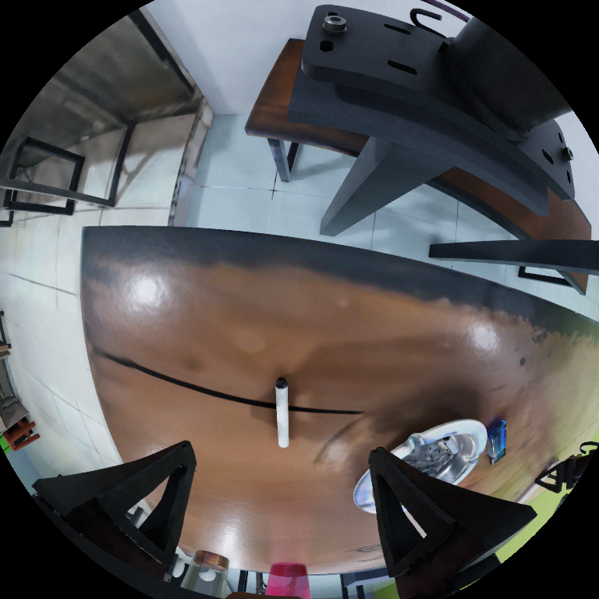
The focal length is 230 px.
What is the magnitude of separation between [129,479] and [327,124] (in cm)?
18.0

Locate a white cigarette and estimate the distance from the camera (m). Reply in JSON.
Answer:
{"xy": [283, 434], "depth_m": 0.122}

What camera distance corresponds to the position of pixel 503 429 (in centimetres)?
12.5

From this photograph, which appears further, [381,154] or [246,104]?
[246,104]

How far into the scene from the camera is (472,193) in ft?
1.244

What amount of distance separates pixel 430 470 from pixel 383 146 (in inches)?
11.31

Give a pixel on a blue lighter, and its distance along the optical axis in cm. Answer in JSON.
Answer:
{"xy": [496, 455], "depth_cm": 13.2}

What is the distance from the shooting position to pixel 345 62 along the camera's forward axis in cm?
5.8

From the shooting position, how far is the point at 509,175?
92mm

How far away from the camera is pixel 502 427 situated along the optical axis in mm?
126

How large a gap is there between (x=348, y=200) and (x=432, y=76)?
271 millimetres

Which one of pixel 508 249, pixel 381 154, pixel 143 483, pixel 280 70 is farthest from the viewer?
pixel 508 249

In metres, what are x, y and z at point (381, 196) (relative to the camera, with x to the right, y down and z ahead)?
(0.108, -0.136, 0.268)

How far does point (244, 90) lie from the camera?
0.563 m

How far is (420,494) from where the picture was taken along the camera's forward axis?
4.5 centimetres

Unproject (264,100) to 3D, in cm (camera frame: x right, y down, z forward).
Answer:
(-7.4, -41.7, 34.8)

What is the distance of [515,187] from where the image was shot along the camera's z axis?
3.69 inches

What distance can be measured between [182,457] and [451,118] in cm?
20.4

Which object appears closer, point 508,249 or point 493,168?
point 493,168
